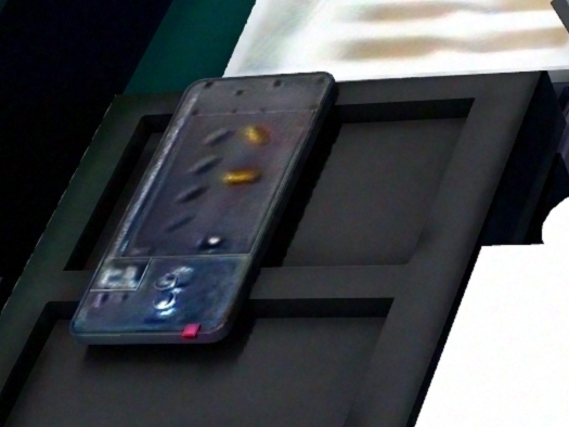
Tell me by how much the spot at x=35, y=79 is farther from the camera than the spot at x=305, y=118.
Approx. 54 centimetres.
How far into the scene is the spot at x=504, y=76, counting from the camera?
Approx. 124 centimetres.
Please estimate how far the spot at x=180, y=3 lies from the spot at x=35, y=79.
Approx. 10 centimetres.
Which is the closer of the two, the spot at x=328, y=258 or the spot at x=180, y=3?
The spot at x=328, y=258.
